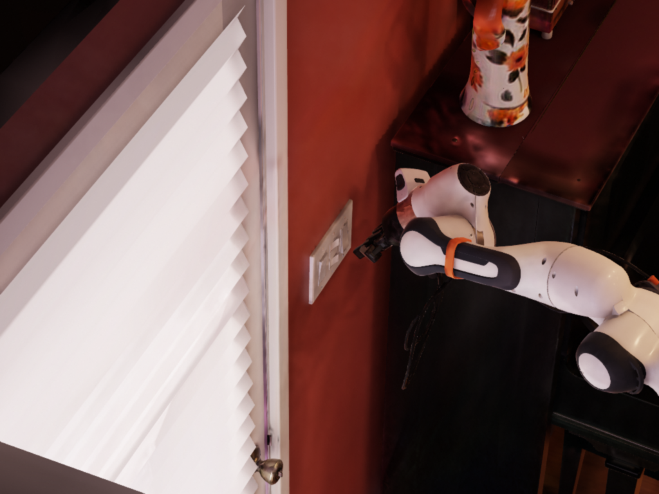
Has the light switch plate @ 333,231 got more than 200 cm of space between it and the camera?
yes
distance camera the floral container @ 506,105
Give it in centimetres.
about 369 cm
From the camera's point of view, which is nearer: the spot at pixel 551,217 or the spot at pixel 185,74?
the spot at pixel 185,74
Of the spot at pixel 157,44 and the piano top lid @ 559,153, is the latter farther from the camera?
yes
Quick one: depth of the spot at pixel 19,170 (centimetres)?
about 242 cm
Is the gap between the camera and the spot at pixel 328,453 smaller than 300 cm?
no
